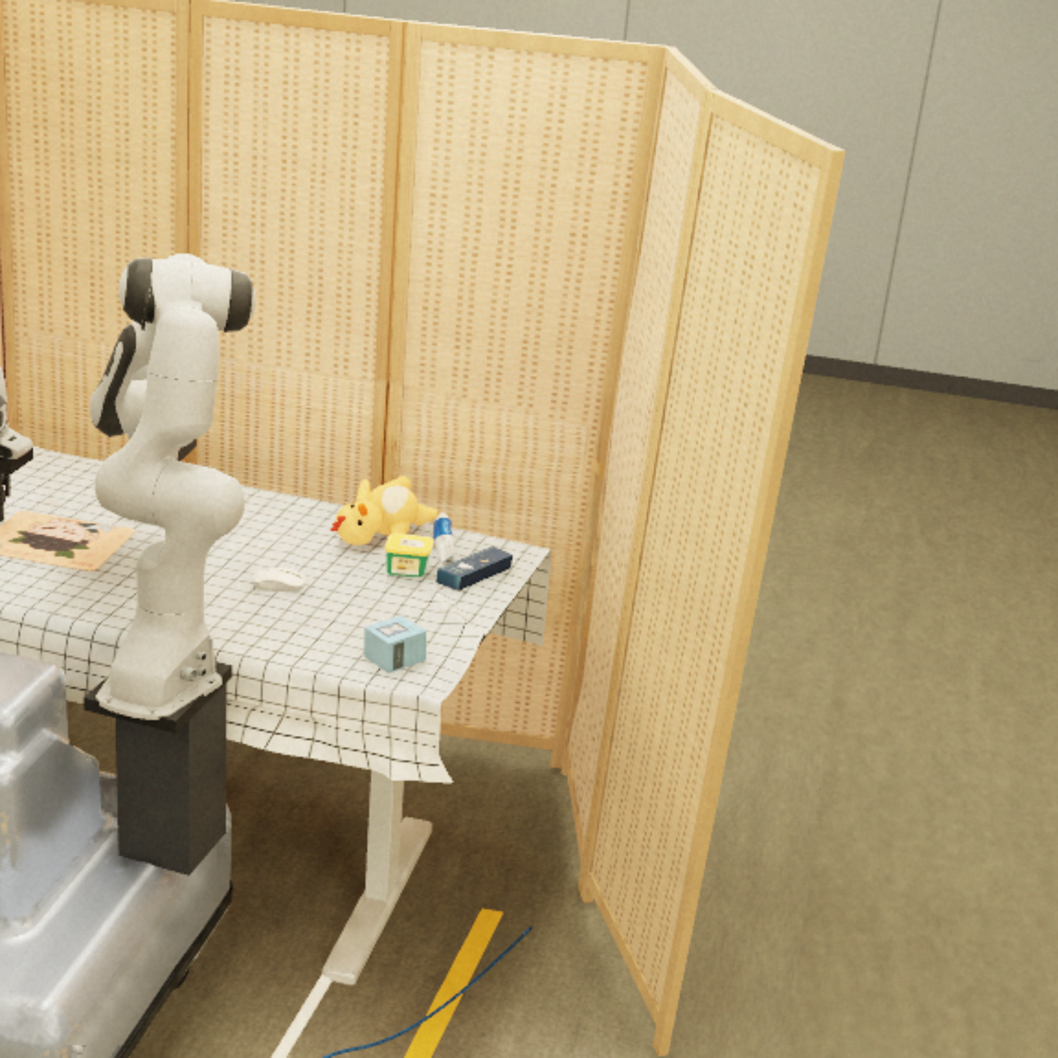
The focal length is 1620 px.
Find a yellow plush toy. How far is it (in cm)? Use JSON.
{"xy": [382, 515], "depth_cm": 331.4}
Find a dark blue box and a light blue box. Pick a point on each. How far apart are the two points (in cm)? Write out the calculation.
Dark blue box: pixel (452, 579), depth ≈ 316.0 cm
Light blue box: pixel (384, 641), depth ≈ 283.4 cm
Difference across the image ≈ 15.4 cm
Depth difference = 316.0 − 283.4 = 32.6 cm
Distance = √(difference across the image² + depth difference²) = √(15.4² + 32.6²) = 36.1 cm
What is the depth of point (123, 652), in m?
2.667
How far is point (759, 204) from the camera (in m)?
2.603
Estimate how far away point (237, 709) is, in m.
2.882
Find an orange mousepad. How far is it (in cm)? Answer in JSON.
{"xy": [17, 537], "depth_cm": 324.5}
